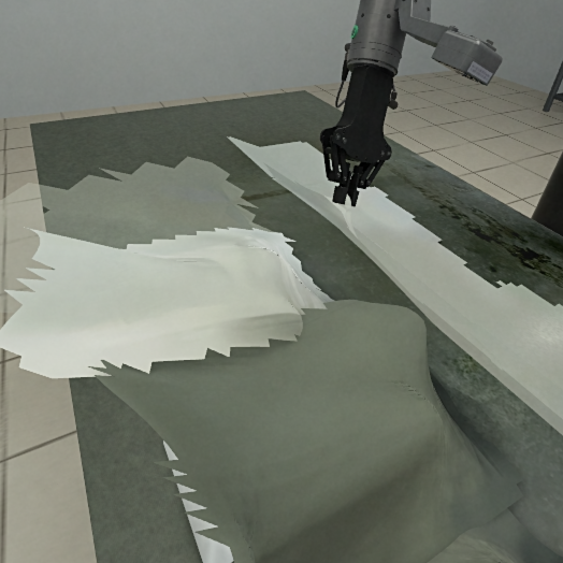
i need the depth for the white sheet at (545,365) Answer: About 454 millimeters.
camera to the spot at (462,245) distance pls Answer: About 644 millimeters.
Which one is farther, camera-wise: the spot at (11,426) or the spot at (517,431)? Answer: The spot at (11,426).
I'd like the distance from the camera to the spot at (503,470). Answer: About 363 millimeters.
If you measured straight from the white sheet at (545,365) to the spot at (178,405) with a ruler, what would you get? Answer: About 404 millimeters.
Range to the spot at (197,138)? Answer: About 951 millimeters.
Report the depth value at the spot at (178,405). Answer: About 302 millimeters.
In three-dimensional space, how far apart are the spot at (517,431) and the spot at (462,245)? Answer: About 323 millimeters.
